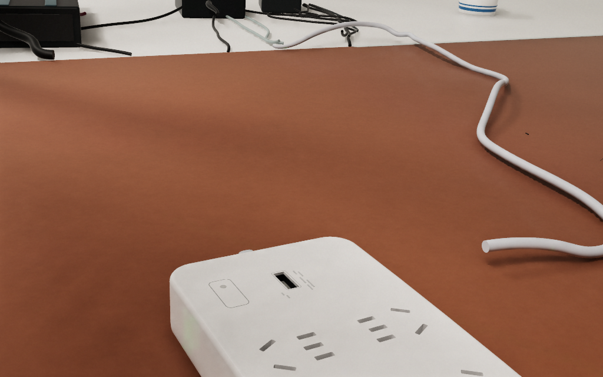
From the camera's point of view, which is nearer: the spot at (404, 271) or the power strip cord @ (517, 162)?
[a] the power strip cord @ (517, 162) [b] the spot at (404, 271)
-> [b]
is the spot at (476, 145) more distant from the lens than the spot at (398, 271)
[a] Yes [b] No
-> [a]
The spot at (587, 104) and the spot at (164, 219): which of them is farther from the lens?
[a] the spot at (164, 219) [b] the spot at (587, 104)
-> [b]
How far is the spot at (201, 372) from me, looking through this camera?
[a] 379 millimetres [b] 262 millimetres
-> [b]
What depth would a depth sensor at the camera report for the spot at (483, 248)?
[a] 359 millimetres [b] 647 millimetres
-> [a]
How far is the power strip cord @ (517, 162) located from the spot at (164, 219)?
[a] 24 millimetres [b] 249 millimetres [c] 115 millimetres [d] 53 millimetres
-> [b]
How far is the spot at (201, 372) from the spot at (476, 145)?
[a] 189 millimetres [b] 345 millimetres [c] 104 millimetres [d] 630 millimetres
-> [b]
